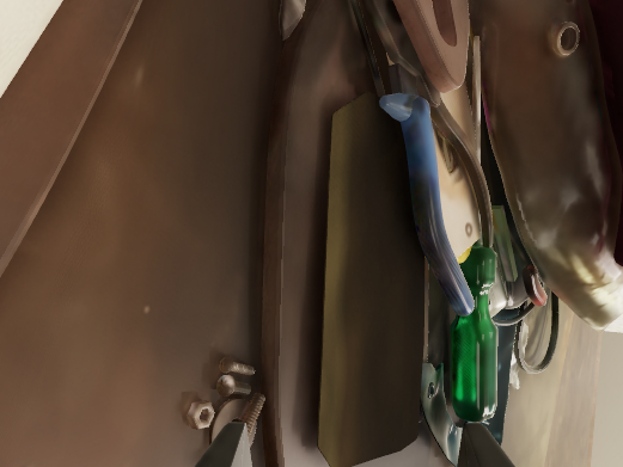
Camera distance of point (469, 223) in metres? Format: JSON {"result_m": 0.330}
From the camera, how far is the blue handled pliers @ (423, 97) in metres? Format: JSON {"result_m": 0.291}
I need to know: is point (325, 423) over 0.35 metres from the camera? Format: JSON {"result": false}
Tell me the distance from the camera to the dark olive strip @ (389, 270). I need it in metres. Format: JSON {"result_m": 0.282}
